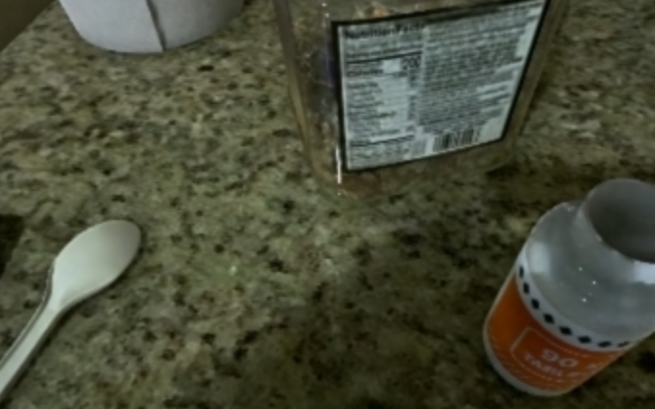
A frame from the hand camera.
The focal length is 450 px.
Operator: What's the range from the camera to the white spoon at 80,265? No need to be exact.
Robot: 24 cm
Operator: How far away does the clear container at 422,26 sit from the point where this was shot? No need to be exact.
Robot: 17 cm
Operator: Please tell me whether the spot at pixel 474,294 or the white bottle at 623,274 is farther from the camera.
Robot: The spot at pixel 474,294
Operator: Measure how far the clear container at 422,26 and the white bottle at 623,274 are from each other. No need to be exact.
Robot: 11 cm
